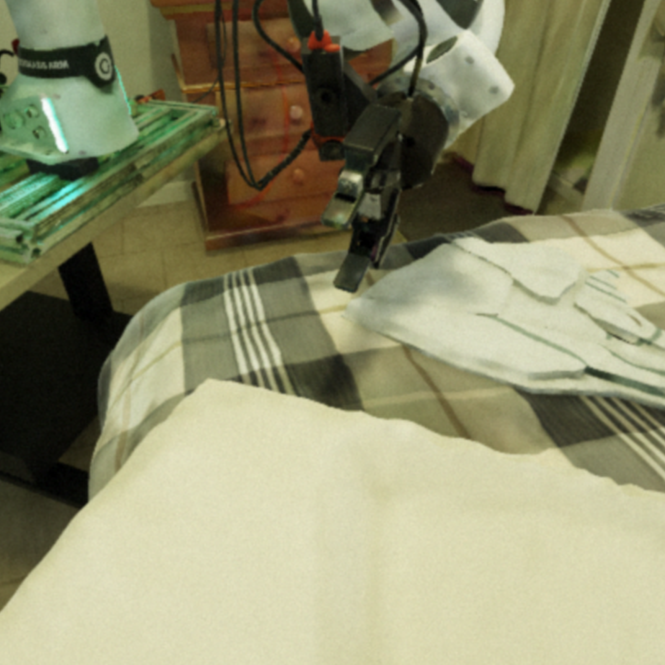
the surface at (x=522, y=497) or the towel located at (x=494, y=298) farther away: the towel located at (x=494, y=298)
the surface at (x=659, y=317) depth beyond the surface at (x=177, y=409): 18.2 centimeters
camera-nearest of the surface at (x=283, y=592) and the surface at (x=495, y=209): the surface at (x=283, y=592)
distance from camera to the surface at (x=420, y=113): 45.3 centimeters
